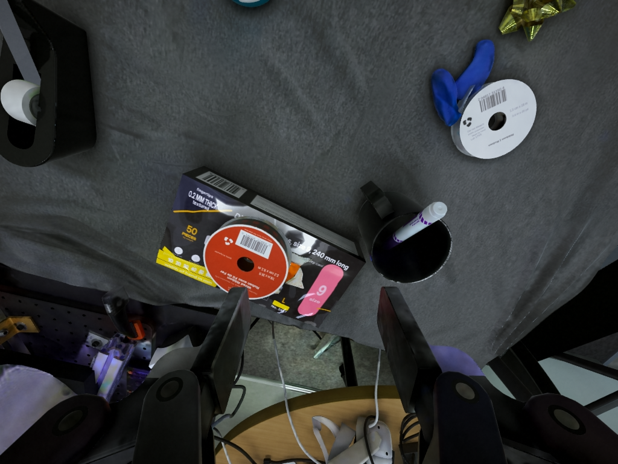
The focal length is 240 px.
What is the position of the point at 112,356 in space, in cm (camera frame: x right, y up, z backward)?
(-33.6, -21.2, -40.5)

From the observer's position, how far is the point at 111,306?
1.189 feet

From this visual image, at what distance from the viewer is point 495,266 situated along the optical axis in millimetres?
372

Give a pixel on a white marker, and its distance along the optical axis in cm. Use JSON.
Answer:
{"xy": [437, 209], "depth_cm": 19.1}

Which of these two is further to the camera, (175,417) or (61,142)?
(61,142)

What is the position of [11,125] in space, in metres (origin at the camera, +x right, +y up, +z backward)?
(-0.311, 0.111, -0.248)

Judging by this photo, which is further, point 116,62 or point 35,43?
point 116,62

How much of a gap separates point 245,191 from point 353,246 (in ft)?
0.540

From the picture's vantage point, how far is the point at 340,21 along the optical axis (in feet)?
0.829

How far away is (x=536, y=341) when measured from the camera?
0.785m

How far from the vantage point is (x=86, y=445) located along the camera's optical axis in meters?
0.049

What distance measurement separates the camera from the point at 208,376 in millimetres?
65

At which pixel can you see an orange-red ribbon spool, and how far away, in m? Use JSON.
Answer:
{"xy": [268, 254], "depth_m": 0.266}

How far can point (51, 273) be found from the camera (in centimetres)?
38.0

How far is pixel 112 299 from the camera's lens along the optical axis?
1.186 feet

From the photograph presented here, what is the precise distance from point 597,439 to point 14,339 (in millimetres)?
703

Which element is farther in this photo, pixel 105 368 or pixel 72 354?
pixel 72 354

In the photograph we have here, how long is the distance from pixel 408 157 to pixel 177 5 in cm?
30.9

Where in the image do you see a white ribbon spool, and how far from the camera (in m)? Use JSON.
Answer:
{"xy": [505, 101], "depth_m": 0.263}

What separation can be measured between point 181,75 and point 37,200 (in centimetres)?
28.5
